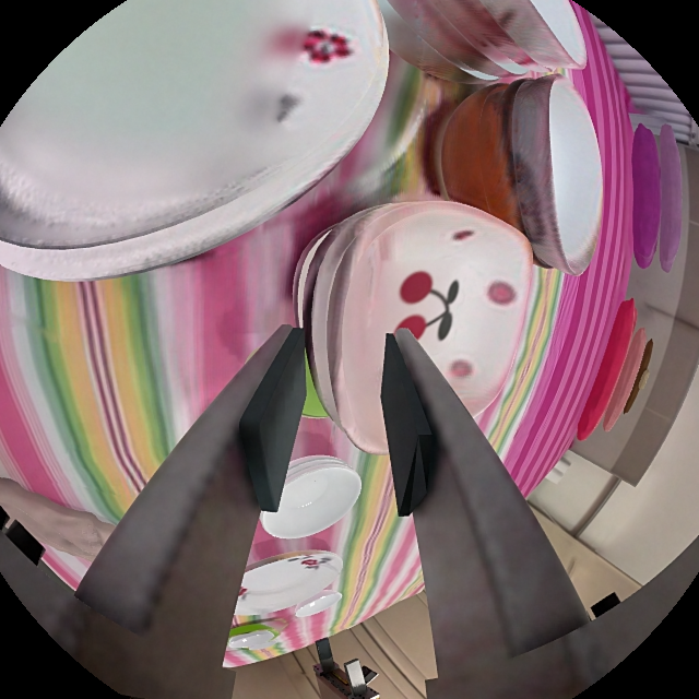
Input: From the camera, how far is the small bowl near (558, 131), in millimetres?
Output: 129 millimetres
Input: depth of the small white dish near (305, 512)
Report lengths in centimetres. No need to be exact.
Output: 20 centimetres
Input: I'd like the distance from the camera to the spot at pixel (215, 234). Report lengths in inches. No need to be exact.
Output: 3 inches
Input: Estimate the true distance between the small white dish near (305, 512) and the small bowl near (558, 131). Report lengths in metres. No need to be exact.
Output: 0.36 metres
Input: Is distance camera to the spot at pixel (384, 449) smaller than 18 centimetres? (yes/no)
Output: yes
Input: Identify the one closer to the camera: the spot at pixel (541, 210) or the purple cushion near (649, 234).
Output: the spot at pixel (541, 210)
